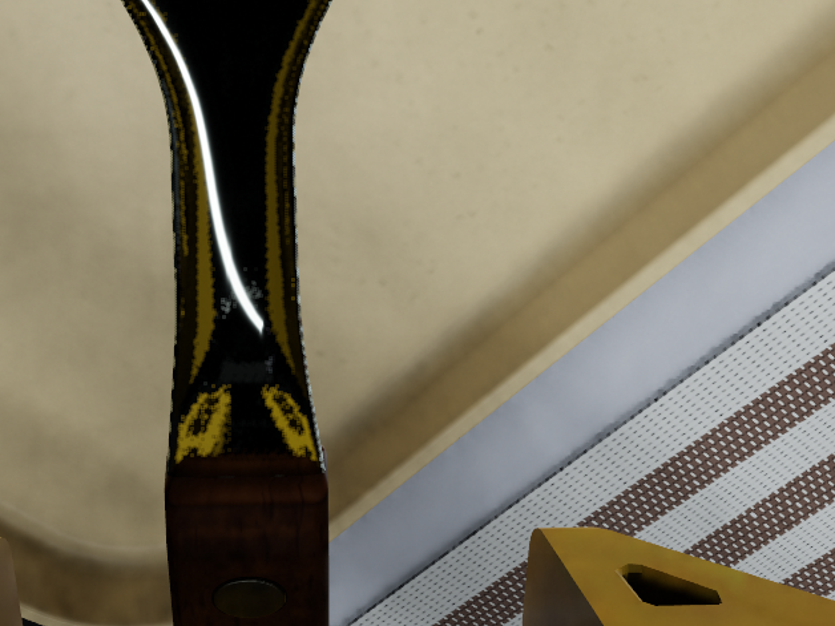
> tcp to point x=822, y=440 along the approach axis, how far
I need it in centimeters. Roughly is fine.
Approx. 11 centimeters.
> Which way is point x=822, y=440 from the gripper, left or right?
Right.
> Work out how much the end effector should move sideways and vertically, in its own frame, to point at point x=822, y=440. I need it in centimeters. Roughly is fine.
10 centimeters to the right, 7 centimeters down.
